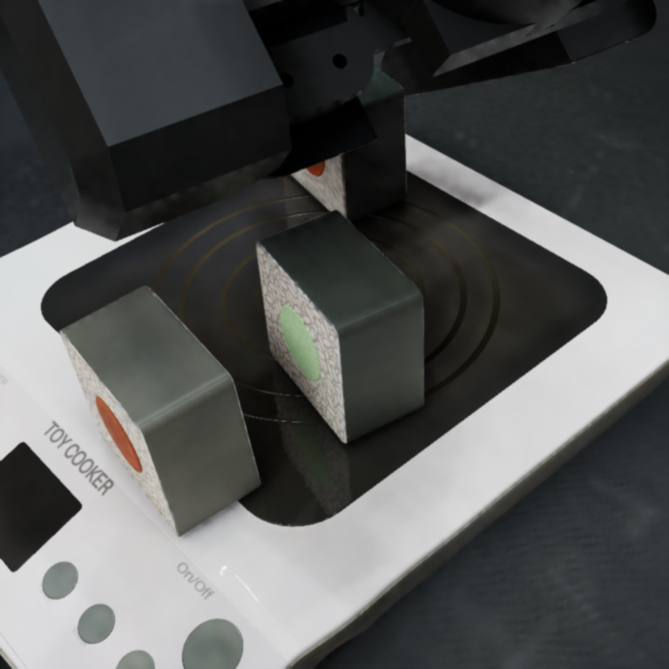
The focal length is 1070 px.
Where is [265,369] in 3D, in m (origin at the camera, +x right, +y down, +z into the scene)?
(-0.017, 0.009, 0.260)

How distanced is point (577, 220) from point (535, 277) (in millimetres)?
81

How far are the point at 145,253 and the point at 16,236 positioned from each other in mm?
88

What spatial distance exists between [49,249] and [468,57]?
0.148 meters

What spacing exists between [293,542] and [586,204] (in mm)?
187

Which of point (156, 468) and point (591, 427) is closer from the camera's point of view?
point (156, 468)

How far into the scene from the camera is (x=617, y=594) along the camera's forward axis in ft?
0.814

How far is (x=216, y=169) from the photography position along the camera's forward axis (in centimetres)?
18.9

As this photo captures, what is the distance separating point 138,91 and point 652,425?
172 millimetres

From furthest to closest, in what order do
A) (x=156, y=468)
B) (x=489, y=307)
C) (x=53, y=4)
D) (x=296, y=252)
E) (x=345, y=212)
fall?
(x=345, y=212) > (x=489, y=307) > (x=296, y=252) > (x=156, y=468) > (x=53, y=4)

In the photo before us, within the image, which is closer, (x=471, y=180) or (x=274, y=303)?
(x=274, y=303)

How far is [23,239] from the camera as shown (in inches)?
14.25

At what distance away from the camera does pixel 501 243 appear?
291 mm

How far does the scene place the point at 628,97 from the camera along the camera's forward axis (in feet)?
1.334

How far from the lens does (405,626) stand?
0.245 m

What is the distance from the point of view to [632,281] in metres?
0.277

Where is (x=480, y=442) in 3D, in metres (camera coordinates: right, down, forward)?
(0.033, 0.024, 0.239)

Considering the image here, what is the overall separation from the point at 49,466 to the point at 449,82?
141 mm

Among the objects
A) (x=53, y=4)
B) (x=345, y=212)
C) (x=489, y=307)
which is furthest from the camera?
(x=345, y=212)

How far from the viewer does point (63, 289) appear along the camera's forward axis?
0.287m

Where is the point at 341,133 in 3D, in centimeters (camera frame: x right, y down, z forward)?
(0.2, -4.2, 22.4)

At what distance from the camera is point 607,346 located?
0.260 meters

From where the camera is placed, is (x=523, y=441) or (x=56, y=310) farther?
(x=56, y=310)
